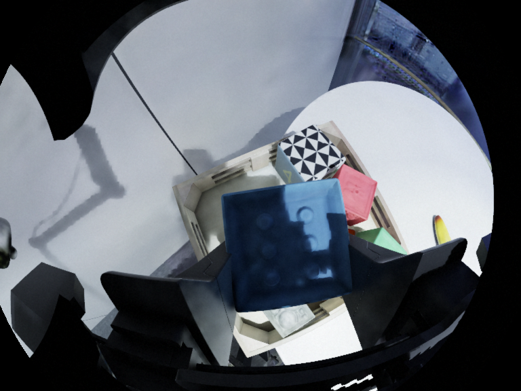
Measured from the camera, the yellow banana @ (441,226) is 28.2 cm away.
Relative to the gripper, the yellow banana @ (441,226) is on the right.
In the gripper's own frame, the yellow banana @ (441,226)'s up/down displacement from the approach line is 9.3 cm down.
